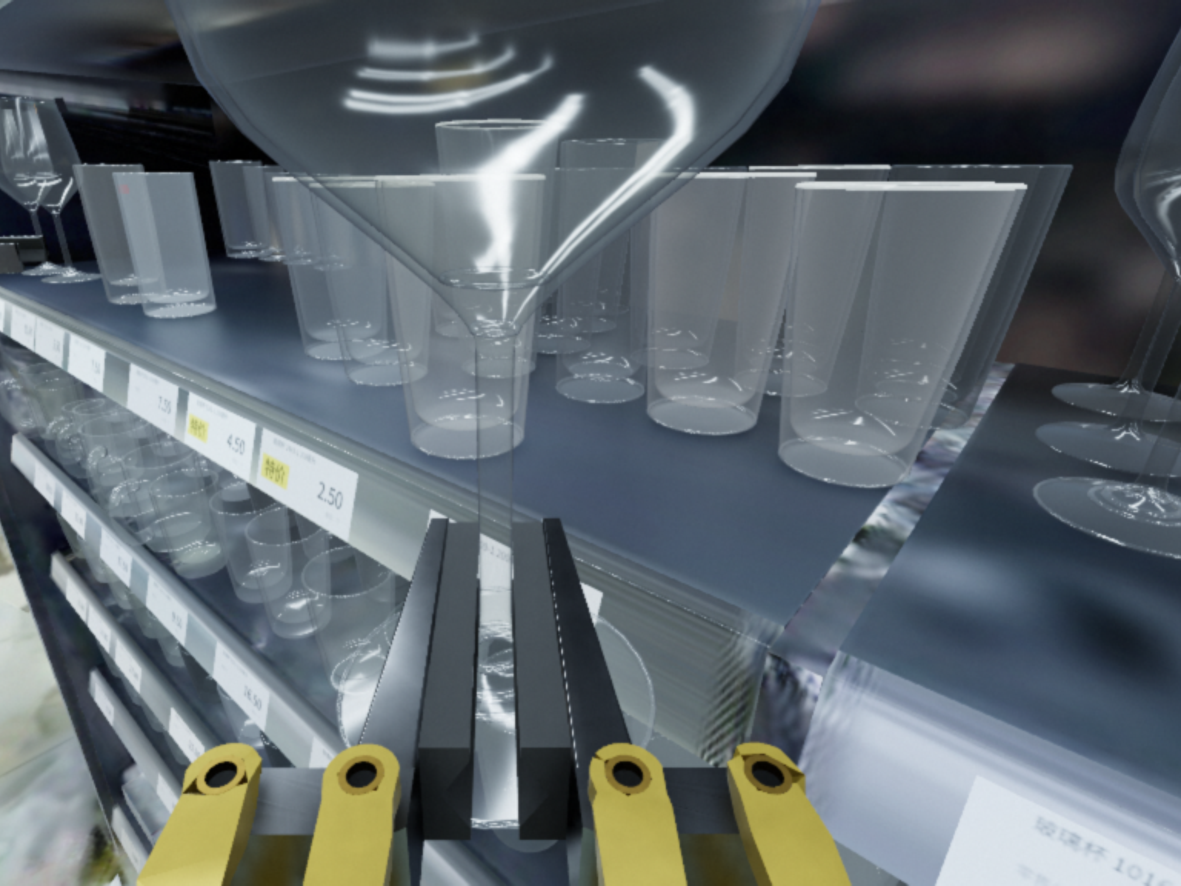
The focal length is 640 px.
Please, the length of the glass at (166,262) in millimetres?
About 132 millimeters

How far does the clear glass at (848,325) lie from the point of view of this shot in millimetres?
About 262 millimeters

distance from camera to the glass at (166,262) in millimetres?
About 618 millimeters

